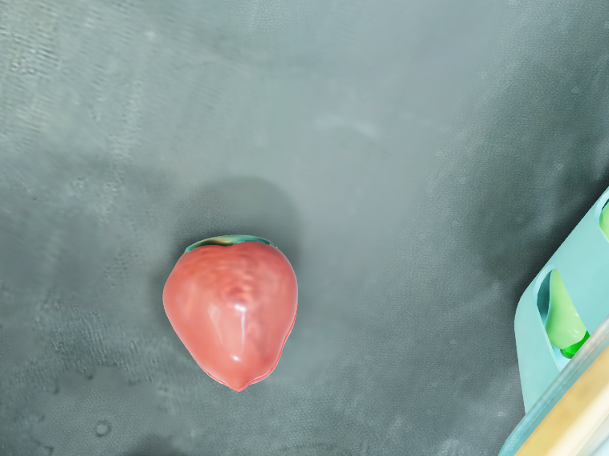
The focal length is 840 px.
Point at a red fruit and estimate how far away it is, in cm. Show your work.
Position in the image: (226, 278)
Edges: (196, 242), (275, 361)
Apparent size = sqrt((275 - 196)^2 + (361 - 242)^2) = 143 px
Real size ≈ 4.7 cm
Depth = focal length * real size / apparent size = 840 * 4.7 / 143 = 27.6 cm
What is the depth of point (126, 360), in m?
0.325
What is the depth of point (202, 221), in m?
0.299
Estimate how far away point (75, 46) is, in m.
0.272
